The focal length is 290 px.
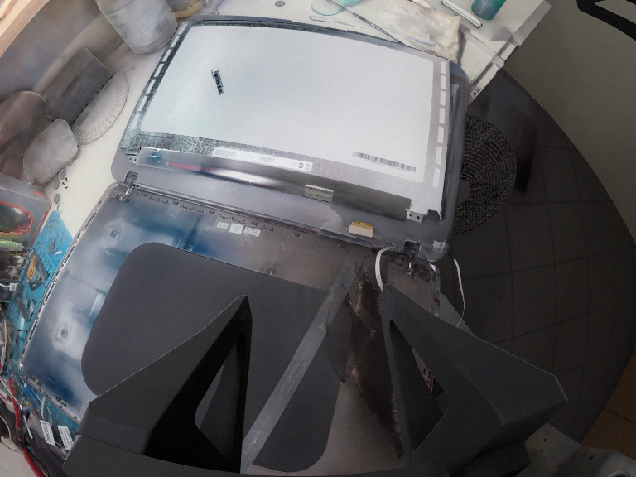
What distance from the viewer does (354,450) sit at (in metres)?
0.180

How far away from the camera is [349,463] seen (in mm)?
173

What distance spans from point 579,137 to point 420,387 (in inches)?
77.98

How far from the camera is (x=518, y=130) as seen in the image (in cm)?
122.5

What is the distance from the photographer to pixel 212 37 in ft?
0.924

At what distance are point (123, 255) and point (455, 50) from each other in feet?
1.511

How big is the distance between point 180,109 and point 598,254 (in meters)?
2.063

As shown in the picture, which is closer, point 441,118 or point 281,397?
point 281,397

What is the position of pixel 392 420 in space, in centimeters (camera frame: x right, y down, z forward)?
(6.0, 14.6, 19.5)

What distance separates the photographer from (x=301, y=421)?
0.618 ft

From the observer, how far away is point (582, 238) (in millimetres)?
1166

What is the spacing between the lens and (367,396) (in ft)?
0.671

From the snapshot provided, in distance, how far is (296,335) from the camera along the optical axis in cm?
22.5

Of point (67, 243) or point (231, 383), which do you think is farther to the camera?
point (67, 243)

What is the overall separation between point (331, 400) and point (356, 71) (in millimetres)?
320

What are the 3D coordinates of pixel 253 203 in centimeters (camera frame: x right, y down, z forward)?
(-6.0, -3.3, 26.6)

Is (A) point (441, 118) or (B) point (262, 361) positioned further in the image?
(A) point (441, 118)
